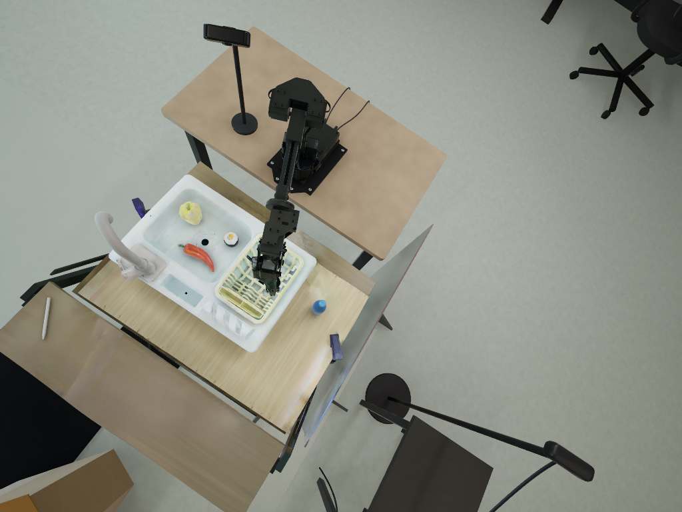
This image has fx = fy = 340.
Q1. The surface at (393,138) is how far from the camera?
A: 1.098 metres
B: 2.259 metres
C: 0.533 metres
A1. A

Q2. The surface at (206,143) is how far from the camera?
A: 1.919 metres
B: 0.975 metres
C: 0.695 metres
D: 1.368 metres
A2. B

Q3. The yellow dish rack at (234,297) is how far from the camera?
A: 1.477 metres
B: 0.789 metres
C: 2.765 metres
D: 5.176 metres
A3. B

